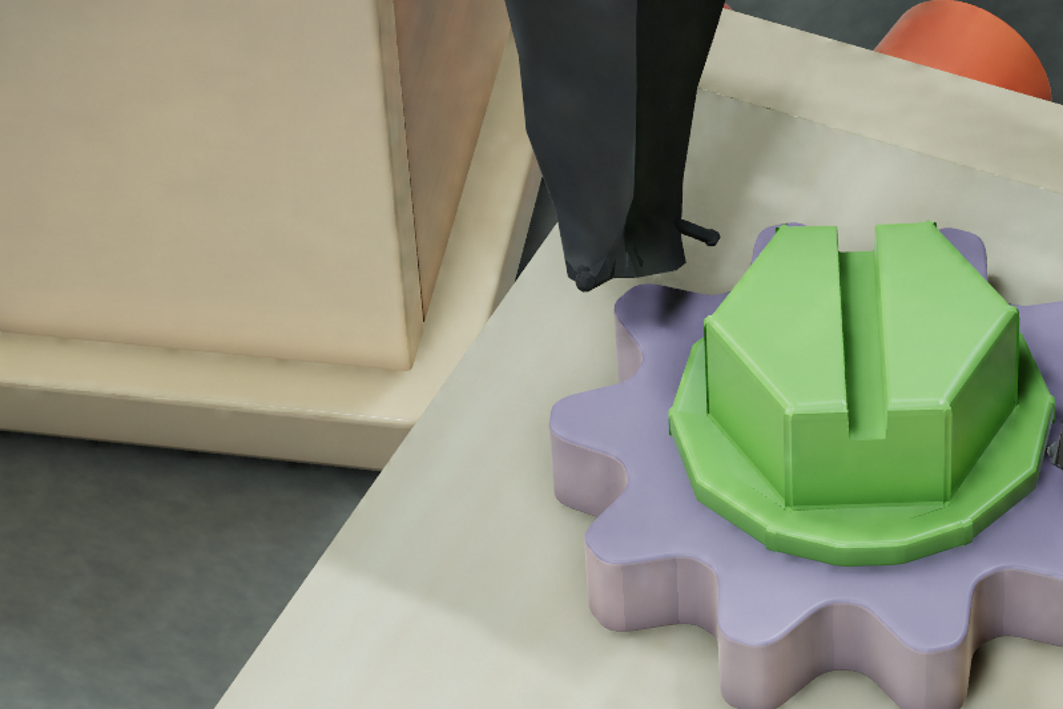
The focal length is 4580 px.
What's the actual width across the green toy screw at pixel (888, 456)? 3.3 centimetres
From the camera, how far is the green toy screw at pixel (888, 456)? 39.1 centimetres
